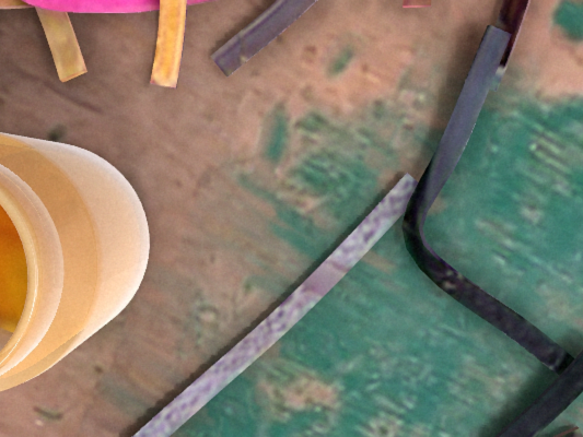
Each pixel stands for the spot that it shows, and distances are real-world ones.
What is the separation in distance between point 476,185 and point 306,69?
7.1 cm

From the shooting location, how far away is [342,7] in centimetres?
21.6

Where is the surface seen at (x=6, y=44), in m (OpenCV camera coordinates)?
(-0.096, -0.059, 0.214)

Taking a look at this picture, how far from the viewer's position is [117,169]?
0.217 meters

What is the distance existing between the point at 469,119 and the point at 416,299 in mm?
65

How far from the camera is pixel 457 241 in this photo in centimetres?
22.0

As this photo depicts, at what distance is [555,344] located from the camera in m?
0.220

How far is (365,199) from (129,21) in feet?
0.331

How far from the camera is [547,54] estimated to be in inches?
8.57

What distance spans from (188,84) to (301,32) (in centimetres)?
4.2

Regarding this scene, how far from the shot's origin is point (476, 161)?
8.63 inches

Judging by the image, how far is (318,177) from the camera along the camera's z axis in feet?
0.716

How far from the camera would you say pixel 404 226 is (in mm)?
216

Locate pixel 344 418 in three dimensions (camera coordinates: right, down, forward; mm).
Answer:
(19, 71, 223)
